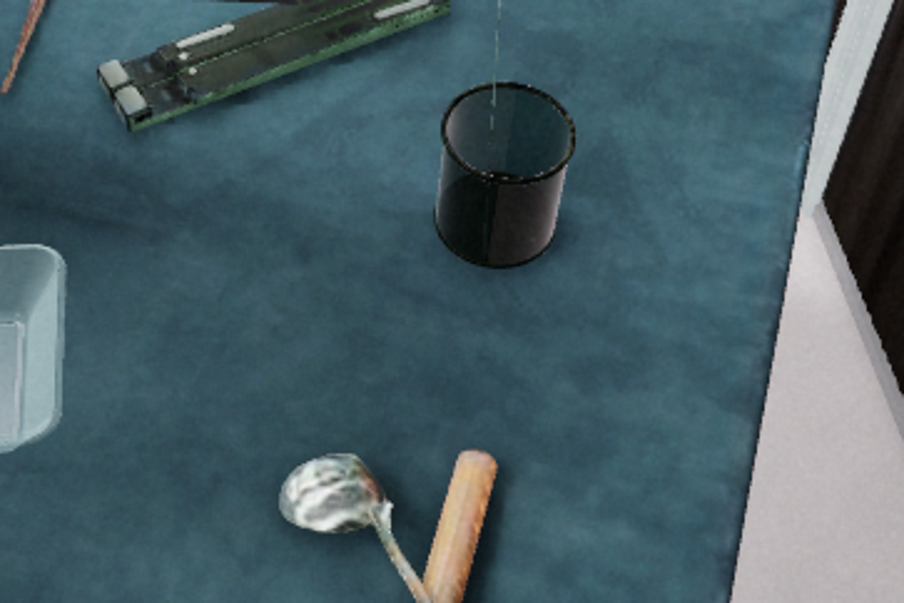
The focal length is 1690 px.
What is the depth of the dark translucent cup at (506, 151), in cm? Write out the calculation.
Real span ≈ 12.6 cm
Opposite edges: (496, 268), (512, 82)
Apparent span = √((512 - 496)² + (268 - 82)²) = 187 px
Depth = focal length · real span / apparent span = 1690 · 12.6 / 187 = 113.9 cm
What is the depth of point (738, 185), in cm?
121.7
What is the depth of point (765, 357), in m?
1.114
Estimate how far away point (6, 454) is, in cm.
101.7
